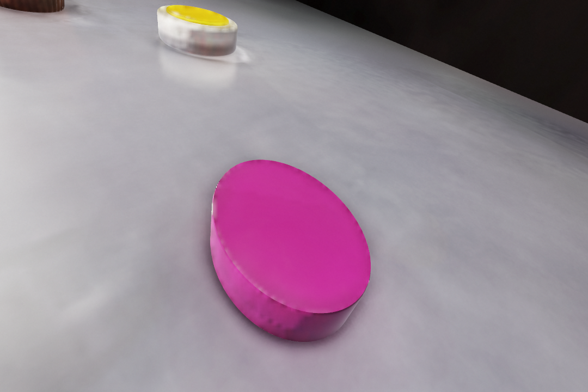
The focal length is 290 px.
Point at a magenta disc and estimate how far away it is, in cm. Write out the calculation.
Pixel: (267, 244)
Edge pixels: (212, 201), (358, 301)
Span in pixels = √((358 − 212)² + (301 − 201)²) = 177 px
Physical span ≈ 4.6 cm
Distance = focal length × physical span ÷ span in pixels = 290 × 4.6 ÷ 177 = 7.5 cm
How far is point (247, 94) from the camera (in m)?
0.175
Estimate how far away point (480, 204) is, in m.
0.142
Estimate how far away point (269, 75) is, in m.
0.208
